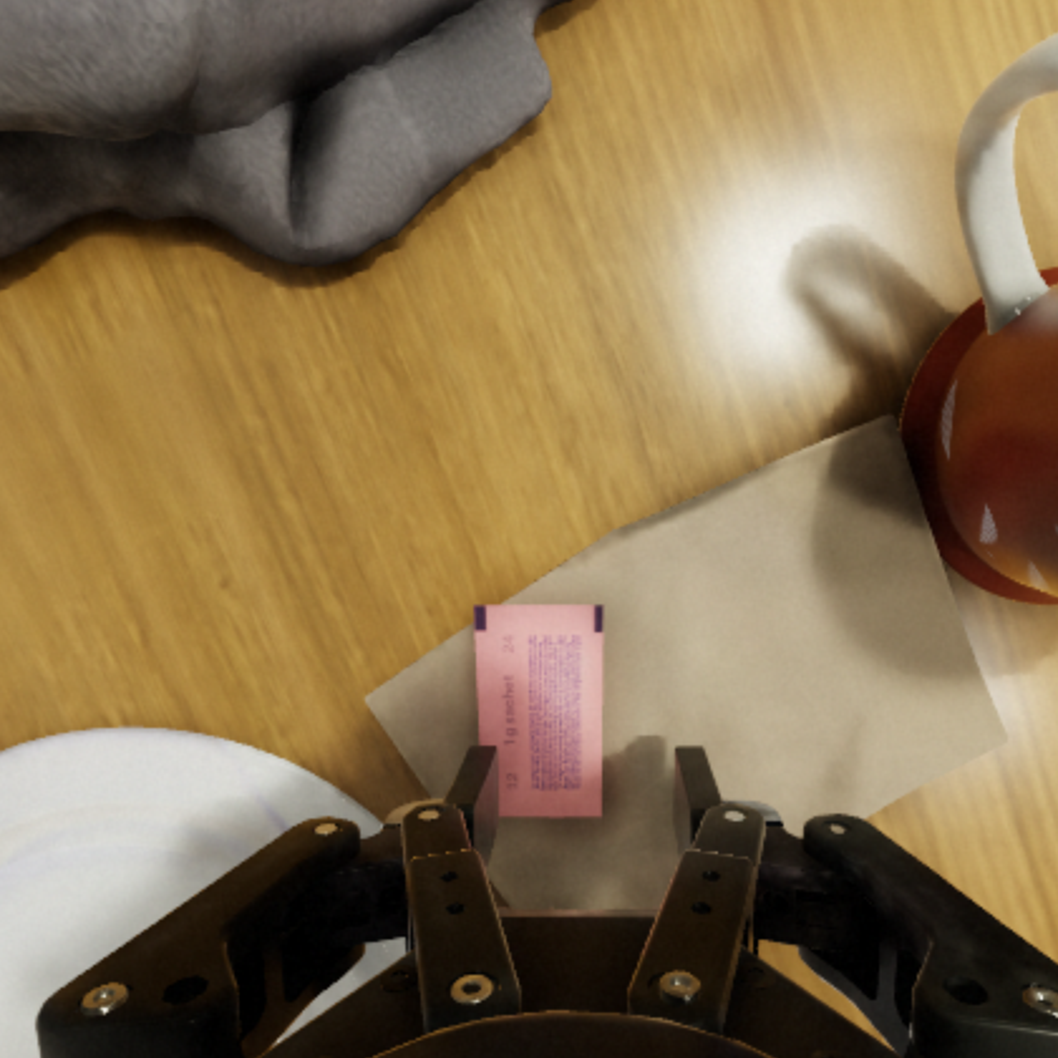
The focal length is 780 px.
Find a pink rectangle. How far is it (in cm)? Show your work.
Position in the image: (535, 666)
Opposite edges: (539, 605), (539, 816)
Size in the image = 816 - 605 = 211 px
True size ≈ 6.0 cm
Distance = focal length × true size / size in the image = 780 × 6.0 / 211 = 22.2 cm
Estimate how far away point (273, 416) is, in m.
0.21
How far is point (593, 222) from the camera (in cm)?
20.2
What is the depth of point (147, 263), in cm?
20.0
